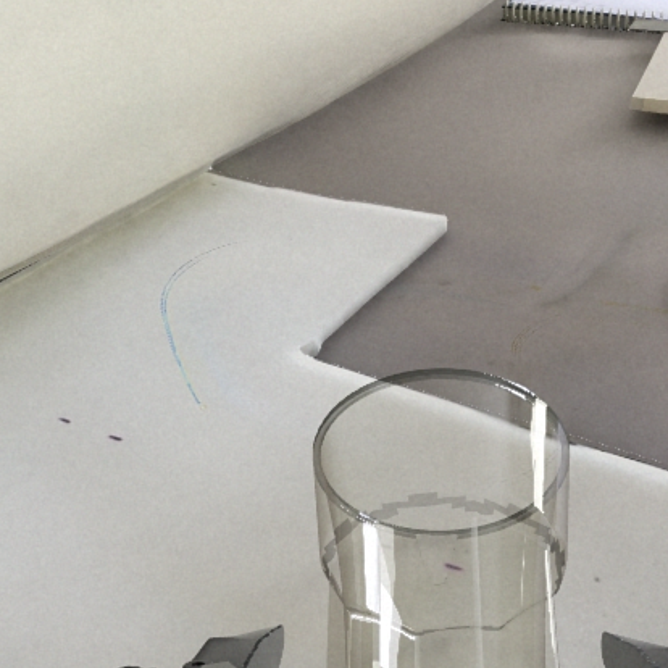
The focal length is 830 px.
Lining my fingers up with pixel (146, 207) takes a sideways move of 7 in left.
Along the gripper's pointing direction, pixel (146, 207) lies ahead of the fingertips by 12 in.
